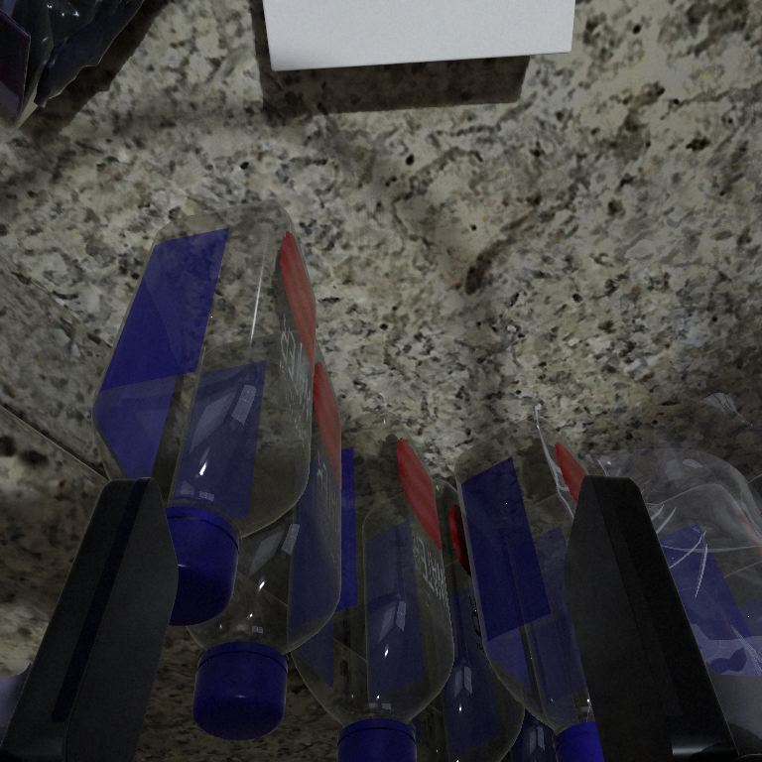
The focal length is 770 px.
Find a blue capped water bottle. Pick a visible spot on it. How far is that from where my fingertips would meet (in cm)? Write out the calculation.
Where the fingertips would meet: at (370, 502), depth ≈ 10.8 cm
Blue capped water bottle: at (202, 324), depth ≈ 25.5 cm
Ahead = object depth − fingertip depth = 25.5 − 10.8 = 14.7 cm
Right of the fingertips ≈ -5.8 cm
Down from the fingertips ≈ -3.6 cm
Distance = √(ahead² + right² + down²) = √(14.7² + (-5.8)² + (-3.6)²) = 16.2 cm
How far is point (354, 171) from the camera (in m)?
0.33
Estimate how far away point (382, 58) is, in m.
0.25
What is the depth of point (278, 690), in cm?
25.2
